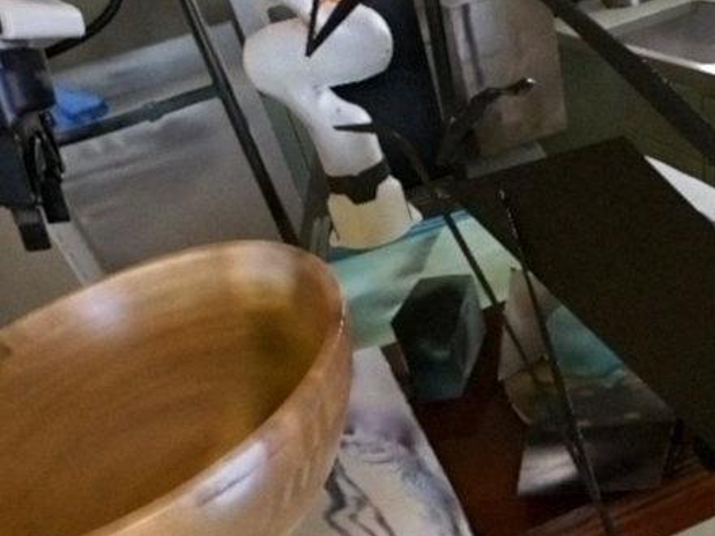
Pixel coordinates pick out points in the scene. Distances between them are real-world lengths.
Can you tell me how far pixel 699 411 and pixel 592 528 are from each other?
0.546 feet

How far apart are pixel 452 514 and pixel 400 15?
131.7cm

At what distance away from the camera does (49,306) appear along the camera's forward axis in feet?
1.654

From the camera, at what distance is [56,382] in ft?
1.645

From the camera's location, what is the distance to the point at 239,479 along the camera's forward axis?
0.292 meters

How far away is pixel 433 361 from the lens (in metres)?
0.472

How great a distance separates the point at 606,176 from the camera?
0.976 ft

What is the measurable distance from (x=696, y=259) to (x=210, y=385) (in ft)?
1.231

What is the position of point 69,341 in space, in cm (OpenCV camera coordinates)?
(-19.4, 5.8, 50.9)

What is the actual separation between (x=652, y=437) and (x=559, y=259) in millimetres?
112

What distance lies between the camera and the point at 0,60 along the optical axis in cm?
63.8

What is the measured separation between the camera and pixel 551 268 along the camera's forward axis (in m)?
0.323

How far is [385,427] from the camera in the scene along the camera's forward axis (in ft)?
1.523

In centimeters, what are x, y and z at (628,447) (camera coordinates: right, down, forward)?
(14.7, 9.8, 33.7)
